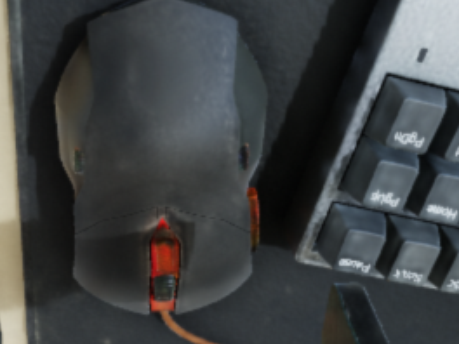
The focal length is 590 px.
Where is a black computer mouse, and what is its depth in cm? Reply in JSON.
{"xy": [200, 115], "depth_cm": 16.7}
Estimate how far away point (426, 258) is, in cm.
19.2
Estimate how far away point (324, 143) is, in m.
0.198
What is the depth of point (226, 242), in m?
0.198
